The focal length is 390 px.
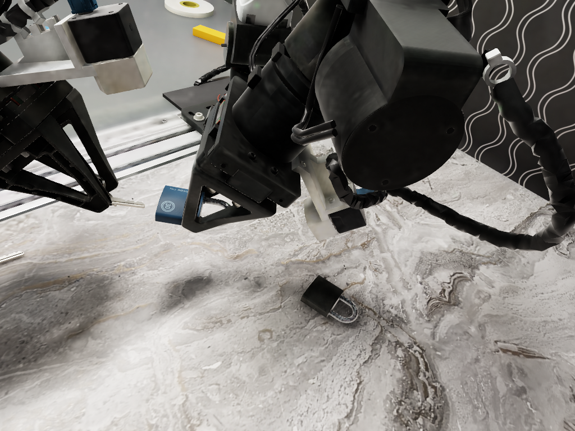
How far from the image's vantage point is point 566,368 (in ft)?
1.200

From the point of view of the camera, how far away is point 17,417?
10.27 inches

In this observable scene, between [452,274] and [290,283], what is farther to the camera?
[452,274]

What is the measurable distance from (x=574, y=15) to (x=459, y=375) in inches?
19.62

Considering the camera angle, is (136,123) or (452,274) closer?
(452,274)

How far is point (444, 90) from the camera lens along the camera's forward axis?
0.157m

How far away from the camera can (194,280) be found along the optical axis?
363 millimetres

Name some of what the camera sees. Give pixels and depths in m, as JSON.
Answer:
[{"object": "black padlock", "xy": [318, 296], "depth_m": 0.360}, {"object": "yellow rectangular block", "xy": [215, 36], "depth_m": 0.750}]

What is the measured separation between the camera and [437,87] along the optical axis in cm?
15.6

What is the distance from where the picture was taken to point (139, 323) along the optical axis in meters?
0.324

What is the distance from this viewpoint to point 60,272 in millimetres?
345

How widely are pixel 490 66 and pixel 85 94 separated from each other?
0.547 meters

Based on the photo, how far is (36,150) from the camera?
0.855 feet

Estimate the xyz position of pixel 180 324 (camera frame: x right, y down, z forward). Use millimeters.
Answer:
(-90, 92, 330)

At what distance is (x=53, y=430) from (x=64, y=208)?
217mm

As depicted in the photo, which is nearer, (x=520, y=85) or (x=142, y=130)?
(x=142, y=130)

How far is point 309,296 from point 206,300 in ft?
0.303

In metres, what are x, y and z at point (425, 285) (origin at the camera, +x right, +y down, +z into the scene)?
(0.144, 0.073, 0.410)
